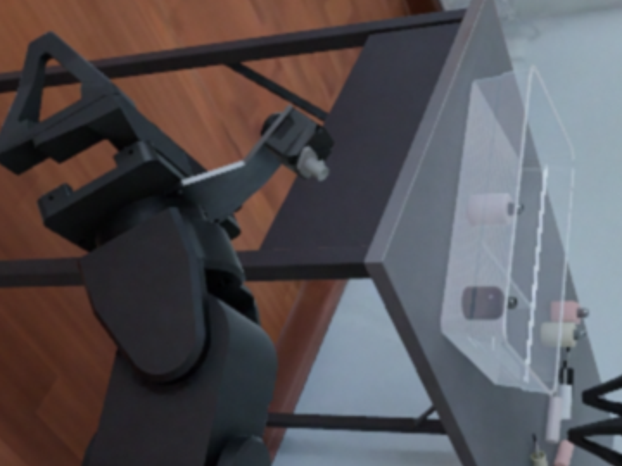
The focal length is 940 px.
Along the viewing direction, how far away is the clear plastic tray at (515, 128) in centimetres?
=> 85.5 cm.
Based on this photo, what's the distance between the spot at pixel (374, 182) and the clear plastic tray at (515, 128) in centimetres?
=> 14.6 cm.
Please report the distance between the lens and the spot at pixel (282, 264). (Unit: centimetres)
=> 77.9 cm.
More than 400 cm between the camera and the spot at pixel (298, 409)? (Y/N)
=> N.
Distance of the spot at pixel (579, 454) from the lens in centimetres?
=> 123.4 cm.
